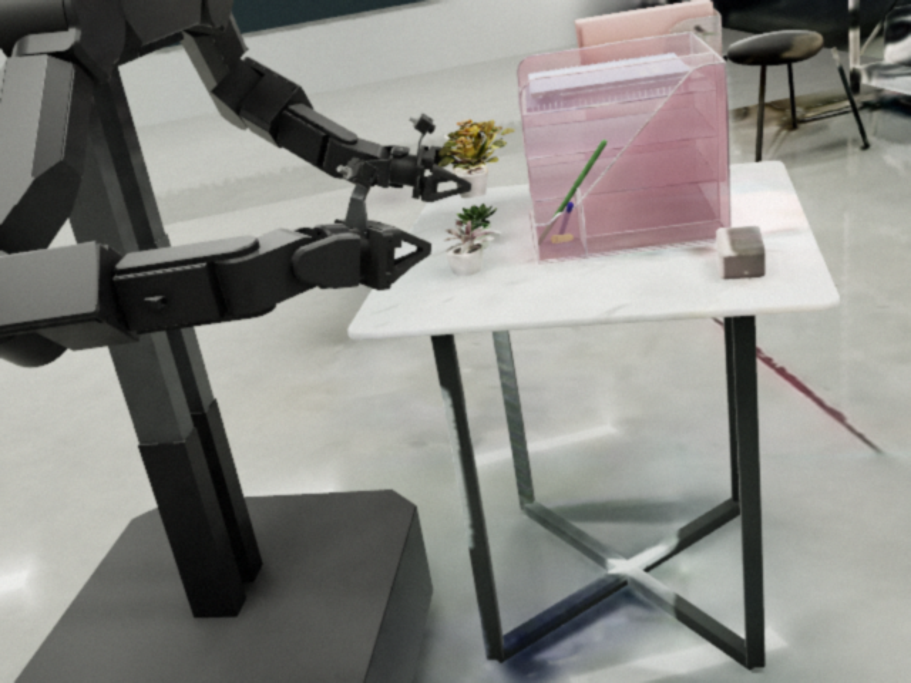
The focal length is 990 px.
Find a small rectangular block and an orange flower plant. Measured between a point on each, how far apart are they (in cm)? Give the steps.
Small rectangular block: at (738, 241), depth ≈ 146.5 cm
Orange flower plant: at (476, 171), depth ≈ 177.7 cm
Gap in the image plane ≈ 41.1 cm
Depth gap = 177.7 - 146.5 = 31.2 cm
Straight-line distance = √(gap in the image plane² + depth gap²) = √(41.1² + 31.2²) = 51.6 cm
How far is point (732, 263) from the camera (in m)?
1.436
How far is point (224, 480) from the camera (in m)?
1.702
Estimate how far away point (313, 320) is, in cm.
356.0
